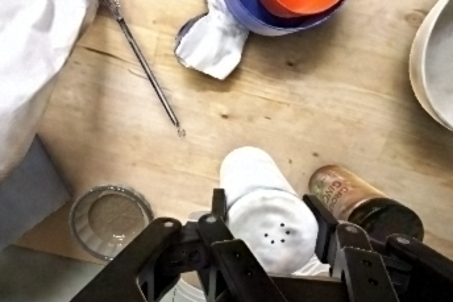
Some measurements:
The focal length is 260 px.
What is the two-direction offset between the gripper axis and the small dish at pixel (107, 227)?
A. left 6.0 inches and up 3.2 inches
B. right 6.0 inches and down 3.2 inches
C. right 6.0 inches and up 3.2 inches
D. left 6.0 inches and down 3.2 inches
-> D.
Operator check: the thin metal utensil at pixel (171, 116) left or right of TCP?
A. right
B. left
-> B.
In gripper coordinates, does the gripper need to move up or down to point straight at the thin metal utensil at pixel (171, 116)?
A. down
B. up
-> B.
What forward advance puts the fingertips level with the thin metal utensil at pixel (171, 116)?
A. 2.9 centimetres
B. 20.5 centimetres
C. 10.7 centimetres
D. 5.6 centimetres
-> C.
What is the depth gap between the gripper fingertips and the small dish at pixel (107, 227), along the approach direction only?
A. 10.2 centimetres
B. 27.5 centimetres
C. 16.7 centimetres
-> A.
